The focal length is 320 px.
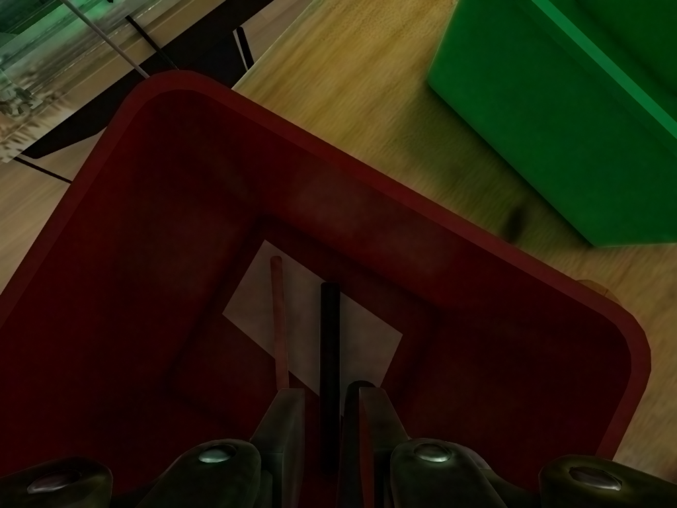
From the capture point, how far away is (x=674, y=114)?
0.174 m

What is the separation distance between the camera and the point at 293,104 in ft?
0.565

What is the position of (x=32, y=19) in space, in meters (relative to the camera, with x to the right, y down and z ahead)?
(-0.350, -0.268, 0.365)

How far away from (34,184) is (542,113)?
148.3 cm

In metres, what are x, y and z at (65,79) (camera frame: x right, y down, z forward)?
(-0.316, -0.201, 0.368)

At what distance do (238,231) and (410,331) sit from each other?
9.9cm

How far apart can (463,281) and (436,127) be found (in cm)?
10.5

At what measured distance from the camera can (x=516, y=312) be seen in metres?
0.104

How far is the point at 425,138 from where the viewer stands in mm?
173

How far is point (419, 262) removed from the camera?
0.359ft

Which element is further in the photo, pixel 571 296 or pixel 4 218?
pixel 4 218

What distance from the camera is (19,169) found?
108.6cm

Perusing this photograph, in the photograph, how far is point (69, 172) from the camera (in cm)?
109.2

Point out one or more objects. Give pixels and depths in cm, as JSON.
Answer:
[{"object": "dark pen", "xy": [328, 311], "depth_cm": 15.1}, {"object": "thin reddish-pink rod", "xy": [280, 319], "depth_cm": 15.4}]

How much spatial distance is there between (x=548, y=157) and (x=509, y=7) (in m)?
0.067

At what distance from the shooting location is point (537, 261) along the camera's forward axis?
0.241 ft

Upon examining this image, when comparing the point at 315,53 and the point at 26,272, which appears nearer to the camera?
the point at 26,272
